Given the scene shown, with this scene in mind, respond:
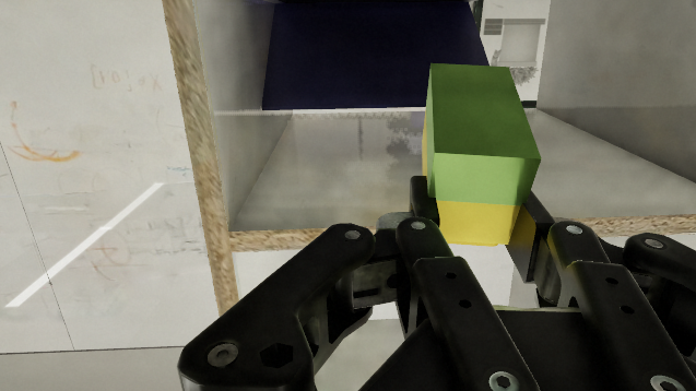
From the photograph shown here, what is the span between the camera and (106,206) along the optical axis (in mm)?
1427

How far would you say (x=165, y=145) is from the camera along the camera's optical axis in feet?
4.426

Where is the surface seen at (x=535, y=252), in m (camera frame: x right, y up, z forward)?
(0.057, -0.017, 0.126)

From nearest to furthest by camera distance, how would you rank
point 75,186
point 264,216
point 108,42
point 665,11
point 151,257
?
point 264,216 → point 665,11 → point 108,42 → point 75,186 → point 151,257

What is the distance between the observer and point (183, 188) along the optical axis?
1402mm

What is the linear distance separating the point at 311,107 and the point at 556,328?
25.6cm

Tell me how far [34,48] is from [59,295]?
2.744 ft

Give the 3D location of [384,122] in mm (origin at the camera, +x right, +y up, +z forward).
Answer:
(38, 75, 441)

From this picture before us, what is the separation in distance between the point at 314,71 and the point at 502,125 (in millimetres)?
223

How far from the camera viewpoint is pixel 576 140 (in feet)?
1.186

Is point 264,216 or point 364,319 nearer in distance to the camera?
point 364,319

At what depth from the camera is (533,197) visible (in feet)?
0.457

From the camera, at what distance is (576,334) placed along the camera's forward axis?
0.268ft

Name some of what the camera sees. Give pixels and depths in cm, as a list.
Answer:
- toy block (472,227): 14.6 cm
- green yellow block (461,160): 12.8 cm

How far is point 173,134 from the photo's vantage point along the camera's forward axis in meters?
1.336

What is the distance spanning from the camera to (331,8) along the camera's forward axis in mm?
386

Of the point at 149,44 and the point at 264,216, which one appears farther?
the point at 149,44

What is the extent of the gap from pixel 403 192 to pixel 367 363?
34.2cm
